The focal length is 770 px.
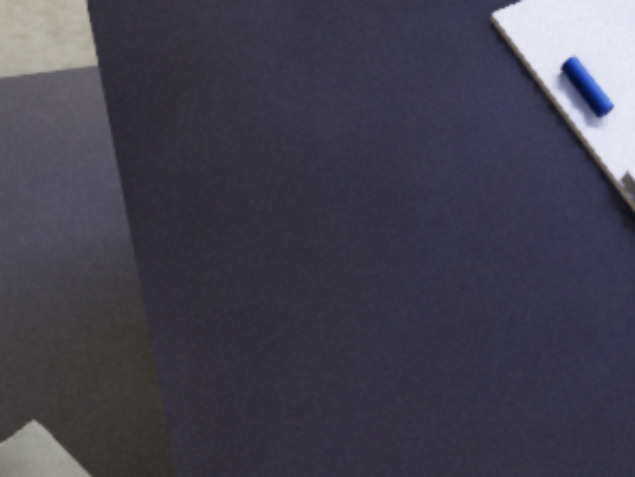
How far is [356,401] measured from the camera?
0.476m

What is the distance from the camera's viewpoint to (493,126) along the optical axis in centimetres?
56.4

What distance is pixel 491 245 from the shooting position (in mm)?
524

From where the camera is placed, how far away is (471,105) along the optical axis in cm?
57.1

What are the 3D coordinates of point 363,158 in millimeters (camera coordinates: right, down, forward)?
(33, -55, 548)

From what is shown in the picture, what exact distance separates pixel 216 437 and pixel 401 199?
200mm

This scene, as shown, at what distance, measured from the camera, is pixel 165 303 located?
0.498 metres

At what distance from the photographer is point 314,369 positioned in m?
0.483

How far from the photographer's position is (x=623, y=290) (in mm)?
514

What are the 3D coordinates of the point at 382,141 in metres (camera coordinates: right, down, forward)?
(0.047, -0.068, 0.554)

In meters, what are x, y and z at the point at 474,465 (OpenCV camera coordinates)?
(0.096, 0.140, 0.461)

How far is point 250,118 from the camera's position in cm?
55.7

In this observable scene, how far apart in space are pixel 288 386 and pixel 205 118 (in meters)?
0.197

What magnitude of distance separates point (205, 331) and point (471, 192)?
0.205m

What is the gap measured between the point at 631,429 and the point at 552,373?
63 mm

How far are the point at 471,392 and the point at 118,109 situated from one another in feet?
0.993

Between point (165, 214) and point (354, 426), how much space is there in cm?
18.4

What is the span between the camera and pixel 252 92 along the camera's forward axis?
1.855 feet
